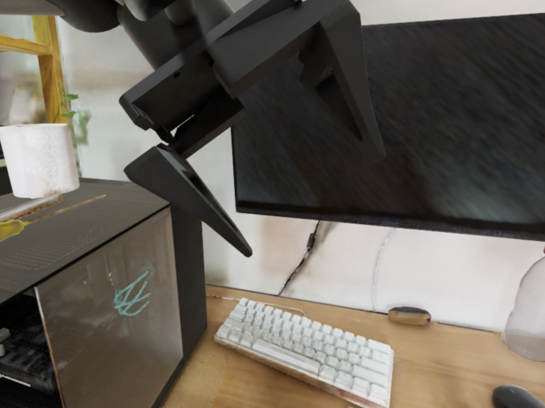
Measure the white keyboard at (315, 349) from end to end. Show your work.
Physical span ≈ 28.6 cm
Edge pixels: (231, 312), (391, 383)
Apparent span = √((391 − 231)² + (383 − 312)²) = 175 px
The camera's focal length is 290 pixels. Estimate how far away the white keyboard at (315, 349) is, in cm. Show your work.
Depth = focal length × physical span ÷ apparent span = 290 × 28.6 ÷ 175 = 47.4 cm
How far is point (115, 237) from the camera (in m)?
0.305
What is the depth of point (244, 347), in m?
0.512
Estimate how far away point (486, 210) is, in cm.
41.0
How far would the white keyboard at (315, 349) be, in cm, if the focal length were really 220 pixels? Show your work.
Depth = focal length × physical span ÷ apparent span = 220 × 28.6 ÷ 175 = 36.0 cm
